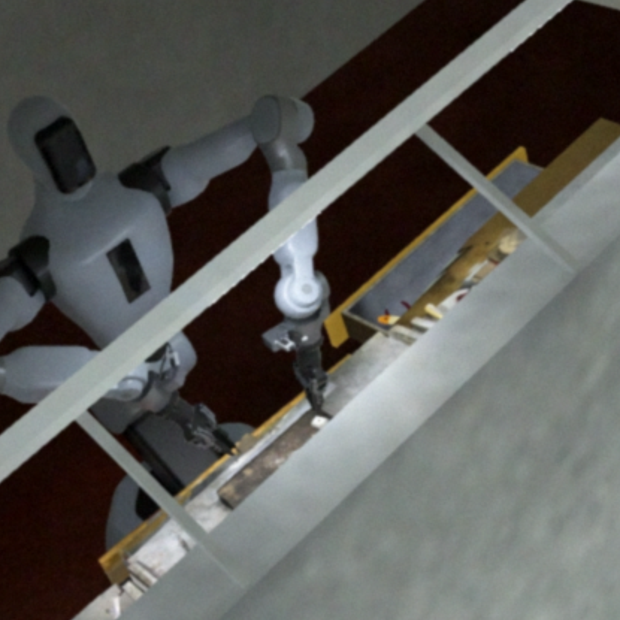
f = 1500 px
How far from the camera would you say the surface at (x=117, y=552) is? (Unit: metres) Round it. Leave out the unit. 3.3
The surface at (x=431, y=232) is how far from the camera? (Unit: metres) Round it. Leave out the unit. 3.8
Compute the depth of the surface at (x=166, y=200) in camera coordinates. (Unit: metres) Round it. Leave out the unit. 3.2
What's the range from the camera to the surface at (x=286, y=123)? (Unit: metres) Round it. Leave out the unit. 3.0
Depth estimate for the surface at (x=91, y=245), please. (Unit: metres) Round it. Leave out the unit. 3.1
